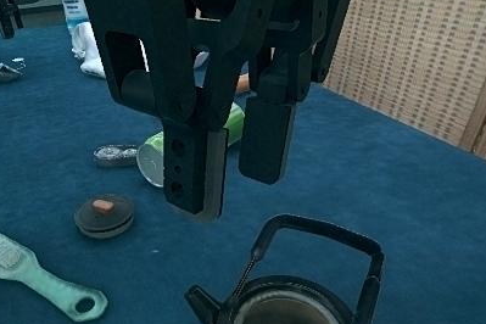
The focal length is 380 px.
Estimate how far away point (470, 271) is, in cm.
31.4
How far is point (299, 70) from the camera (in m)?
0.155
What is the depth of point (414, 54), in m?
0.828
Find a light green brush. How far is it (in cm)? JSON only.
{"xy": [4, 251], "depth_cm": 33.5}
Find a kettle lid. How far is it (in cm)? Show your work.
Position in the image: (119, 216)
Edges: (74, 216), (132, 216)
Size in the image = 132 - 74 = 58 px
Physical size ≈ 5.7 cm
Depth = focal length * physical size / size in the image = 380 * 5.7 / 58 = 37.3 cm
